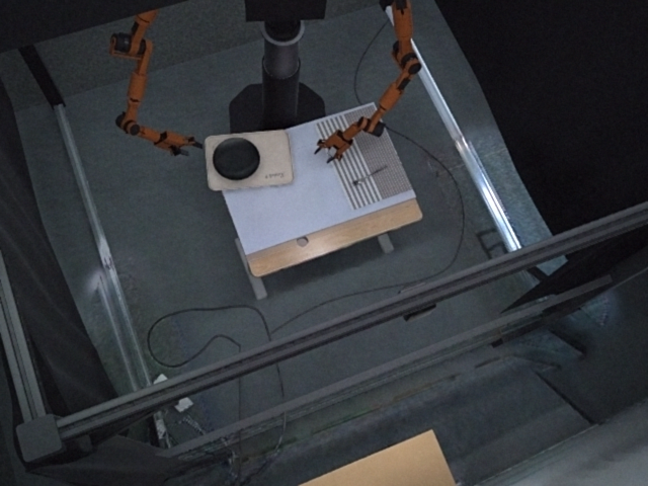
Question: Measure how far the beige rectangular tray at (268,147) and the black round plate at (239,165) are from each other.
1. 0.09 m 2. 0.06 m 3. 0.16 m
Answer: 3. 0.16 m

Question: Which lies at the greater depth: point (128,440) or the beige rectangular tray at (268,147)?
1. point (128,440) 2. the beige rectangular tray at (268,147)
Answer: 2. the beige rectangular tray at (268,147)

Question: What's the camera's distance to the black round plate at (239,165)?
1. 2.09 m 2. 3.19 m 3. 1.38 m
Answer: 2. 3.19 m

